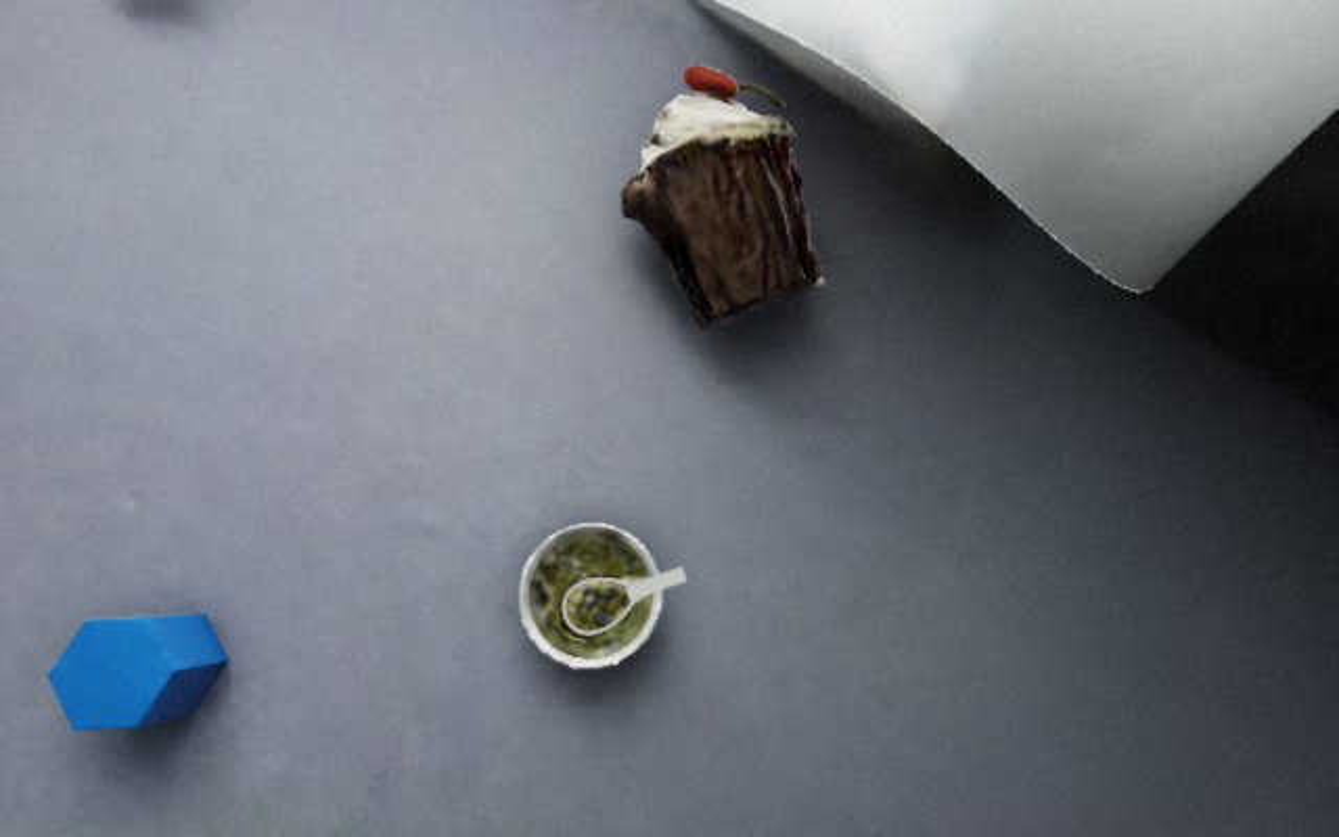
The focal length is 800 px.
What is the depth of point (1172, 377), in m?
0.292
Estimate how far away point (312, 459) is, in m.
0.263
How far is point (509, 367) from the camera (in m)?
0.274
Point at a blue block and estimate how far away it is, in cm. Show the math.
Position in the image: (93, 689)
Edge pixels: (135, 617), (142, 725)
Size in pixels = sqrt((142 - 135)^2 + (725 - 617)^2) = 108 px
Actual size: about 2.9 cm
Depth = focal length * actual size / size in pixels = 800 * 2.9 / 108 = 21.5 cm
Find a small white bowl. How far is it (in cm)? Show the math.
Position in the image: (620, 589)
Edge pixels: (550, 657), (629, 535)
Size in pixels = sqrt((629 - 550)^2 + (657 - 535)^2) = 145 px
Actual size: about 4.3 cm
Depth = focal length * actual size / size in pixels = 800 * 4.3 / 145 = 23.7 cm
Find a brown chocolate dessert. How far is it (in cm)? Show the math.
Position in the image: (693, 193)
Edge pixels: (687, 67), (738, 321)
Size in pixels = sqrt((738 - 687)^2 + (321 - 67)^2) = 259 px
Actual size: about 8.1 cm
Depth = focal length * actual size / size in pixels = 800 * 8.1 / 259 = 25.0 cm
